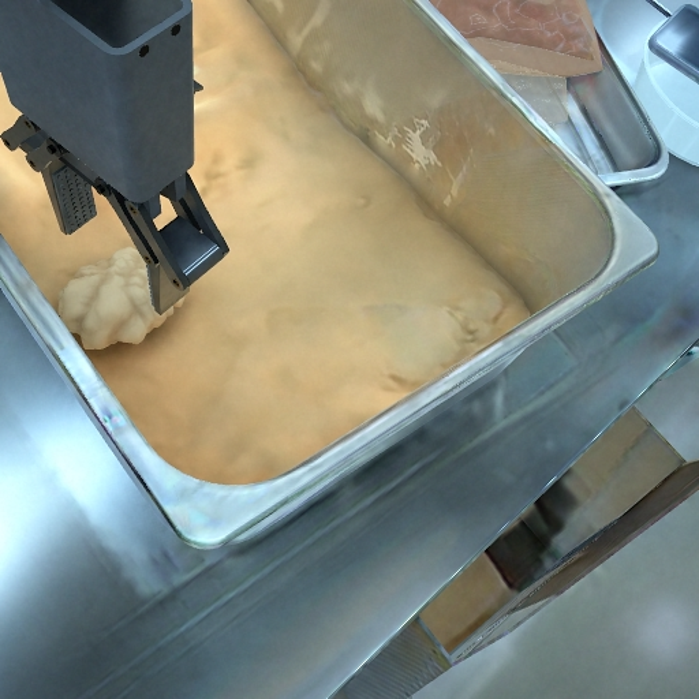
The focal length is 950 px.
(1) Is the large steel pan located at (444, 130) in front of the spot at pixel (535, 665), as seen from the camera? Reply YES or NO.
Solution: YES
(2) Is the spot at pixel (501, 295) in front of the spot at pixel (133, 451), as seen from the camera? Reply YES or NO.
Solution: NO
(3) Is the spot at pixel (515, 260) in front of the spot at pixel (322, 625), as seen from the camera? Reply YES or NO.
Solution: NO
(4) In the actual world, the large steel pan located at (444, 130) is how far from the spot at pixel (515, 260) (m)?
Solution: approximately 0.099 m
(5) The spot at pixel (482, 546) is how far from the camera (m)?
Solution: approximately 0.589 m
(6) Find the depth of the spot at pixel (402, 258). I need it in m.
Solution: approximately 0.640 m
